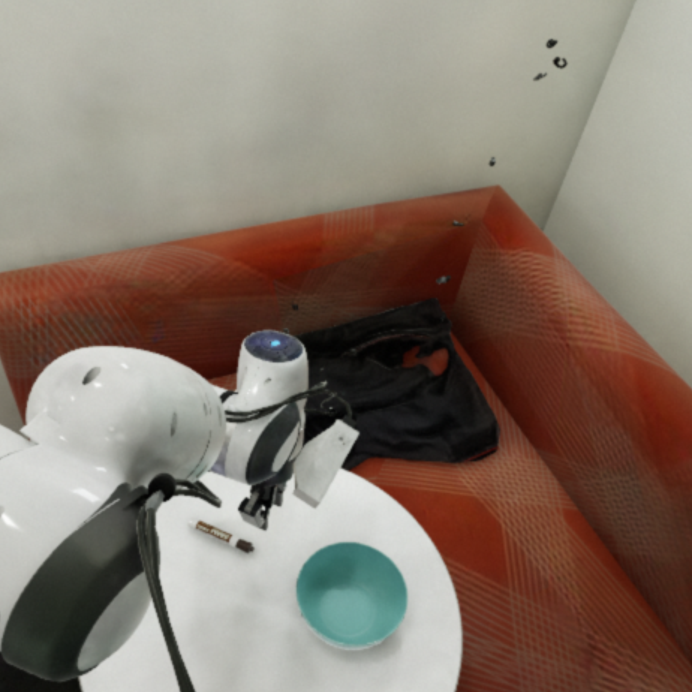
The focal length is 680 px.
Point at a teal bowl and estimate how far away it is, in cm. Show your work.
Location: (369, 599)
Opposite edges: (311, 555), (390, 634)
Apparent span = √((390 - 311)² + (634 - 555)²) = 112 px
True span ≈ 16.9 cm
Distance = focal length · true span / apparent span = 680 · 16.9 / 112 = 102.6 cm
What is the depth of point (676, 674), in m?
1.310
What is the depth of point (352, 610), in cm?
107.8
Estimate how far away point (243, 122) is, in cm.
140.8
